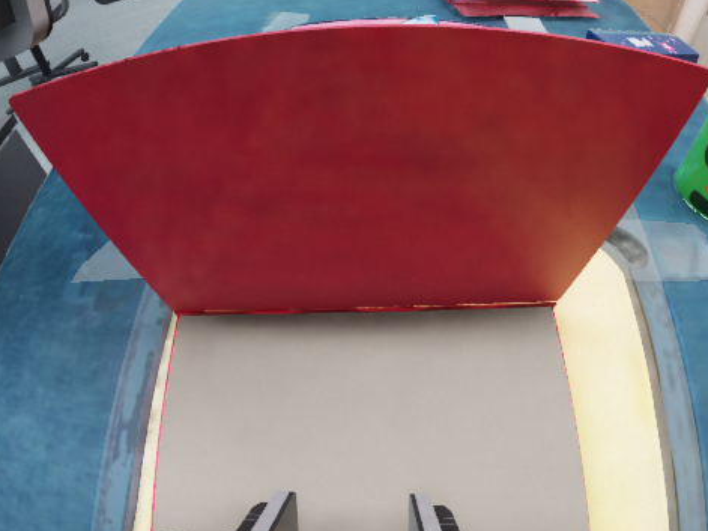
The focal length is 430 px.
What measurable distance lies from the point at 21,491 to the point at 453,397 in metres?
0.27

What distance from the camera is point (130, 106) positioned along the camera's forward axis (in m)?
0.11

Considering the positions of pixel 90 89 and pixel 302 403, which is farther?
pixel 302 403

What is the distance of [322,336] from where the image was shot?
226 millimetres

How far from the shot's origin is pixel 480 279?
20.5 cm

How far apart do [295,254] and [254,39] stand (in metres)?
0.10

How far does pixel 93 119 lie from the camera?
0.12 m

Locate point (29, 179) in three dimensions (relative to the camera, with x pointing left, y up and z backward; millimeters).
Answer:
(425, 119, -450)

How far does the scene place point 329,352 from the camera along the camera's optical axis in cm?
22.1

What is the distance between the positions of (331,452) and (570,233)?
148mm

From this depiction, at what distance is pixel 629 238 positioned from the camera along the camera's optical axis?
26.3 centimetres

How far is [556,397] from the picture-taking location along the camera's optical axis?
198 mm

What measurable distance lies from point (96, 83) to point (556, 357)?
236 mm

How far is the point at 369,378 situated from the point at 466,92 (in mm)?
146

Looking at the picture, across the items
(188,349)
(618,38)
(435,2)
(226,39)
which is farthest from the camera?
(435,2)

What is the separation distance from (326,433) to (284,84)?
15.6cm

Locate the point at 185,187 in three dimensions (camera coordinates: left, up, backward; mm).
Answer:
(61, 29, -148)

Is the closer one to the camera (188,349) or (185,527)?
(185,527)

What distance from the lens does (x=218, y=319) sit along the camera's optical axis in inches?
9.26

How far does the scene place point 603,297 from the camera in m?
0.24

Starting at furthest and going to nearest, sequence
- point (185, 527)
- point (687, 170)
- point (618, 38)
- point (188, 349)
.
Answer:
point (618, 38)
point (687, 170)
point (188, 349)
point (185, 527)

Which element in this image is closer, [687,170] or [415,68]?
[415,68]

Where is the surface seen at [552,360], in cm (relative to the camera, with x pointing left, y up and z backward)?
(-10.5, -4.9, -20.9)
